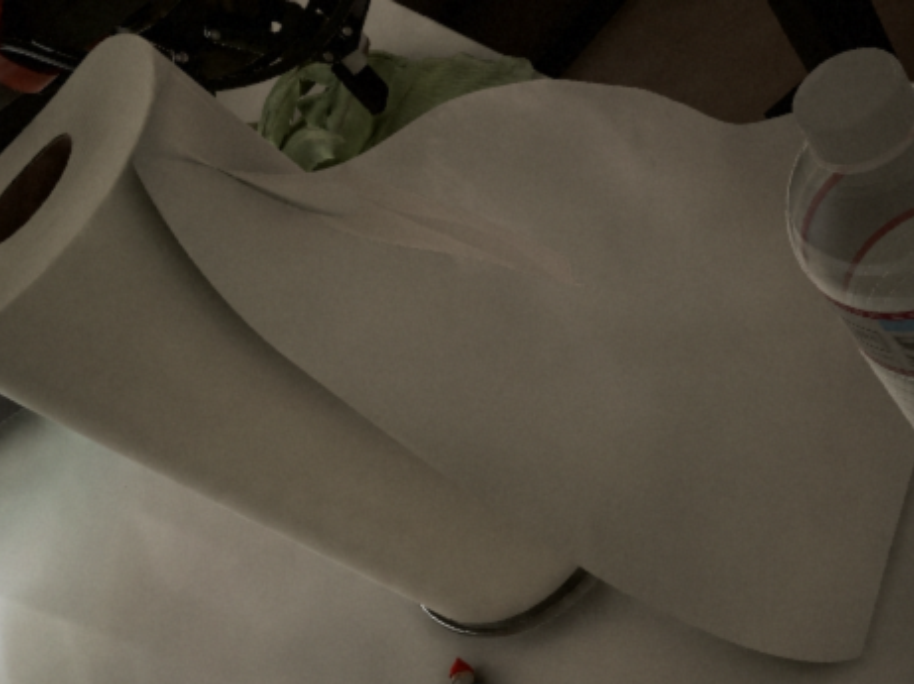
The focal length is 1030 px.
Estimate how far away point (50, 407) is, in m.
0.337
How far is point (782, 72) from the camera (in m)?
1.580
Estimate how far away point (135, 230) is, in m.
0.301
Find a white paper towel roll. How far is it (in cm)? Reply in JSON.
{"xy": [524, 260], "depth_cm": 38.2}
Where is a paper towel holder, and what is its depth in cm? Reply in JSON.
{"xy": [579, 587], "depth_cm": 45.2}
